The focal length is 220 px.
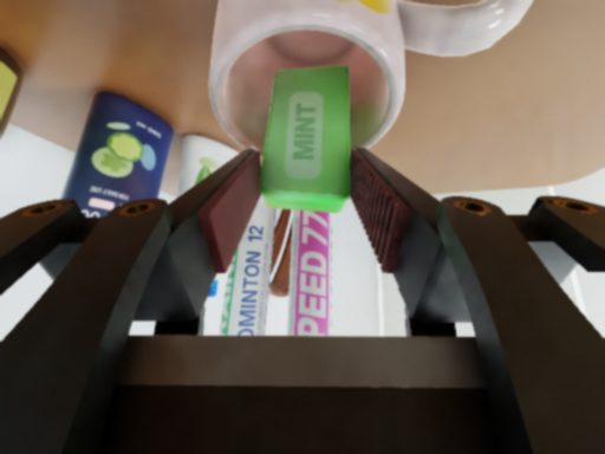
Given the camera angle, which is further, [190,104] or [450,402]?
[190,104]

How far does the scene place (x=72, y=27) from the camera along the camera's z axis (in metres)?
0.172

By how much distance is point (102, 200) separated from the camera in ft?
0.686

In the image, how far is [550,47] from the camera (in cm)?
17.0

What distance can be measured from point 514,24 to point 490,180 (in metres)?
0.384

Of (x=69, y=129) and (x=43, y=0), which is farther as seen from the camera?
(x=69, y=129)

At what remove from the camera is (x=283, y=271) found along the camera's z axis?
775mm

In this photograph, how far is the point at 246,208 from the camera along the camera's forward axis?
8.9 cm

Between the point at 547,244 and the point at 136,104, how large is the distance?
328 mm

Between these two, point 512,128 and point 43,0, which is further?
point 512,128

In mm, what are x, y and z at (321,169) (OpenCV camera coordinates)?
(10, -30, 114)

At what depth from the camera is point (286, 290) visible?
798mm

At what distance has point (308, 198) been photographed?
11.2 centimetres

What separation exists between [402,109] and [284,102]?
0.559ft

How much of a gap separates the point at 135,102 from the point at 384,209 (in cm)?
29.8

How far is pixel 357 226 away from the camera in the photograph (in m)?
1.422

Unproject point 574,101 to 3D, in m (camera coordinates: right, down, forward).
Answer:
(0.267, -0.124, 0.216)
